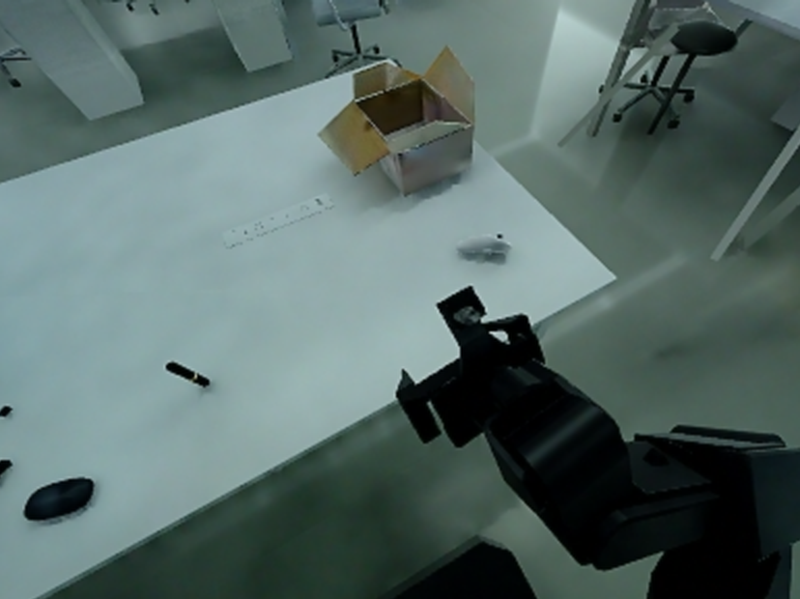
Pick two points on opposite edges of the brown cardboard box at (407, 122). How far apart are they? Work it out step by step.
True size ≈ 38.6 cm
Edges: (336, 154), (474, 93)
Apparent size = √((474 − 336)² + (154 − 93)²) = 151 px
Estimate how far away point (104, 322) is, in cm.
74.1
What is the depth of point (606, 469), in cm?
19.6
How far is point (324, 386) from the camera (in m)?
0.65
